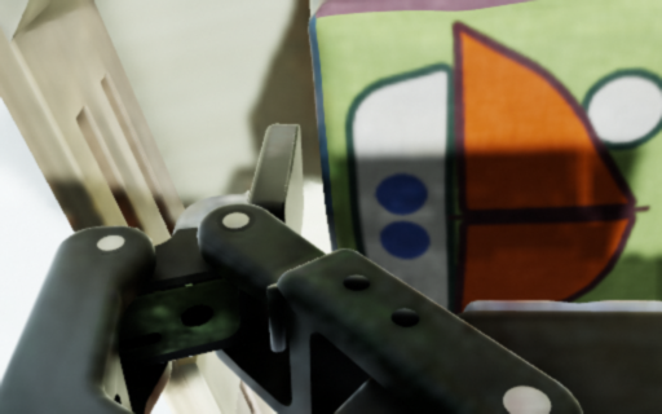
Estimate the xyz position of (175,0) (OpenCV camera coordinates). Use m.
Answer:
(-0.041, -0.055, 0.197)

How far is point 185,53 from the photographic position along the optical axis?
0.205 metres

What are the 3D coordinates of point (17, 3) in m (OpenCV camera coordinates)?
(-0.062, -0.041, 0.148)

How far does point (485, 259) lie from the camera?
143mm

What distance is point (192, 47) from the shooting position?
0.669 feet

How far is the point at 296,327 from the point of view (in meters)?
0.099

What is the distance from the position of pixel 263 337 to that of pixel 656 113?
7.7cm

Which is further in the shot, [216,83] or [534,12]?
[216,83]

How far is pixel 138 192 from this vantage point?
0.657 ft

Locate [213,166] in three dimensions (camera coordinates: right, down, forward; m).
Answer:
(-0.035, -0.012, 0.224)

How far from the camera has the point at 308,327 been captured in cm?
9.5

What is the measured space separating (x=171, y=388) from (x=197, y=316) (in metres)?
0.099

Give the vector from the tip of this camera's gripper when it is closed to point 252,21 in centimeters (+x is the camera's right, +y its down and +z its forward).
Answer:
(-5.8, -3.3, 3.0)

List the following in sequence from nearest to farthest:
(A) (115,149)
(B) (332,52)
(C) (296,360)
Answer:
(C) (296,360), (B) (332,52), (A) (115,149)

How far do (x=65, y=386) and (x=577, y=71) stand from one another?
0.300 feet

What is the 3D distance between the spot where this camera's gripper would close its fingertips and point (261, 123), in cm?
7.3

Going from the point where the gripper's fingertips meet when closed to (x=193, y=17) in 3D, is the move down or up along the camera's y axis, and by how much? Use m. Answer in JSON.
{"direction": "up", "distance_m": 0.034}

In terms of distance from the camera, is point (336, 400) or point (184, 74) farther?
point (184, 74)

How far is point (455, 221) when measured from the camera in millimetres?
139

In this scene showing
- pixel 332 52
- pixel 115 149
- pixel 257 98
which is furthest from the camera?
pixel 257 98

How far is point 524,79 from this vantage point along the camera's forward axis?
124 millimetres

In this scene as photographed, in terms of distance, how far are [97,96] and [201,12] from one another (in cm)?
3.6

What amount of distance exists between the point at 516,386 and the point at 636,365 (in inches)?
0.83

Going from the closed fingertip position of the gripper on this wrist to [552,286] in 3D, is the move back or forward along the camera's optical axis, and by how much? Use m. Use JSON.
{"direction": "back", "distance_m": 0.024}

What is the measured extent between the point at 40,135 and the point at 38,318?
7.9cm

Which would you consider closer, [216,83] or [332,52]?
[332,52]

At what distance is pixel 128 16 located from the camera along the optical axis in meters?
0.199
